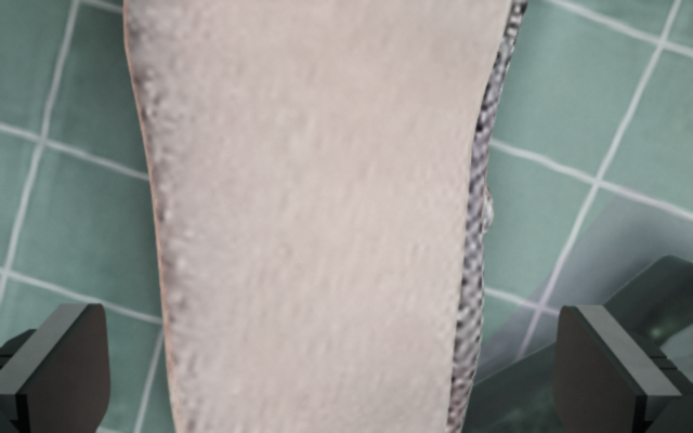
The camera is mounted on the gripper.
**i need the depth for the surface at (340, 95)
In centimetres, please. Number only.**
16.1

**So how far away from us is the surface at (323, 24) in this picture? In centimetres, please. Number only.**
15.6

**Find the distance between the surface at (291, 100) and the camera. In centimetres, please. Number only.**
15.7

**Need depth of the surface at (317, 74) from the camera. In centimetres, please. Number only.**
15.8

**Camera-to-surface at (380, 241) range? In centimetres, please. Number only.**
17.0

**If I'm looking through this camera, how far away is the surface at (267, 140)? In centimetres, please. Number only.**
15.8

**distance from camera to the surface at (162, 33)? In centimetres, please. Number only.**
15.2

